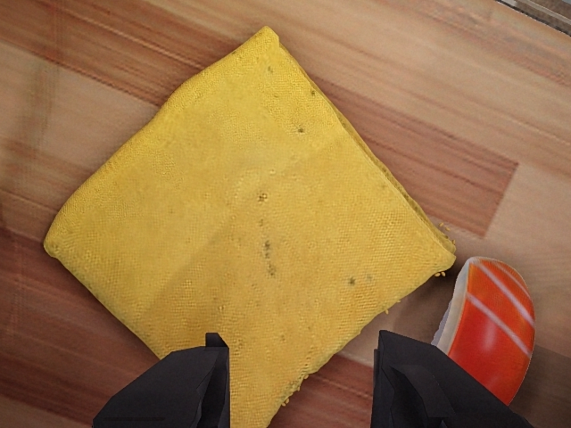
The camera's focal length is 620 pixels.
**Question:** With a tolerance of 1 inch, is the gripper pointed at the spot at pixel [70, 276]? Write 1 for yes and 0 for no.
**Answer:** 0

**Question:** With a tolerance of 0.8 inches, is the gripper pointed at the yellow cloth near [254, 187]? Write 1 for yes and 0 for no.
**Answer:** 0

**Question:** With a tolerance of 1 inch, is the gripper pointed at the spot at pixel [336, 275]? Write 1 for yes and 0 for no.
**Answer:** 1

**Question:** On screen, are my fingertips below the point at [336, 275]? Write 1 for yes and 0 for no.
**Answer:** 1

